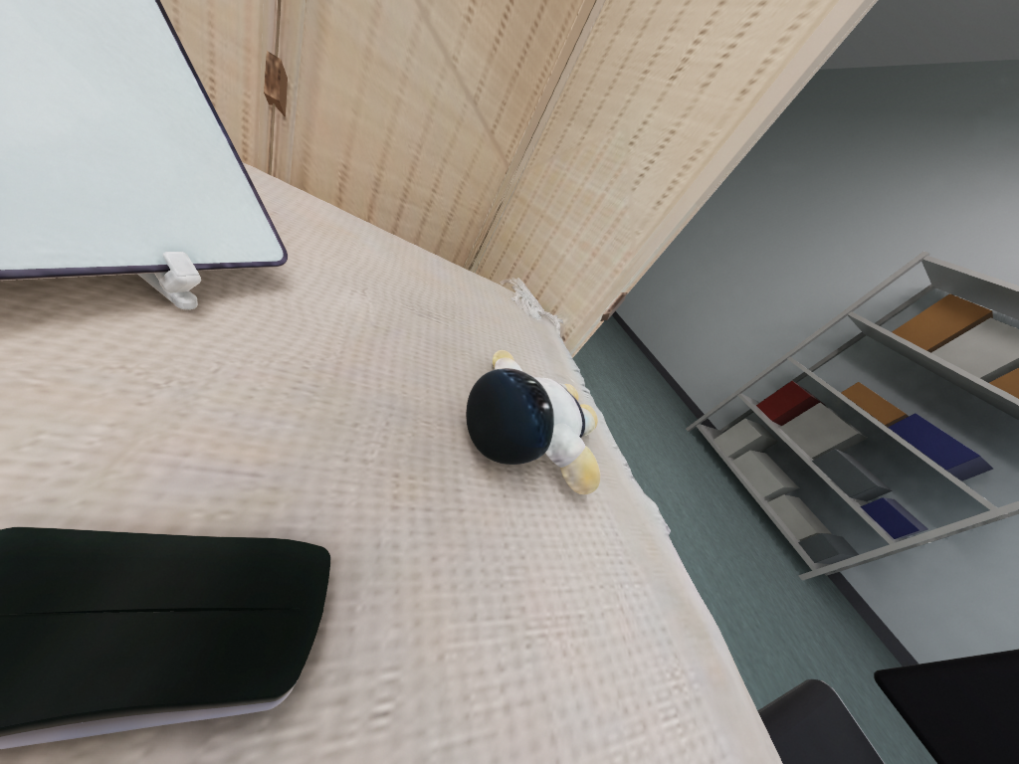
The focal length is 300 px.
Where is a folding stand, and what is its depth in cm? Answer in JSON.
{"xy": [182, 270], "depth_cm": 20.3}
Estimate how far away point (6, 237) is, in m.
0.153
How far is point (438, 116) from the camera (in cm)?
57.3
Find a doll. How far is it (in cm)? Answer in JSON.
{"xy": [544, 413], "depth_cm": 24.1}
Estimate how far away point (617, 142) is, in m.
0.543
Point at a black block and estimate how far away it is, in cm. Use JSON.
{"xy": [133, 600], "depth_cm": 10.8}
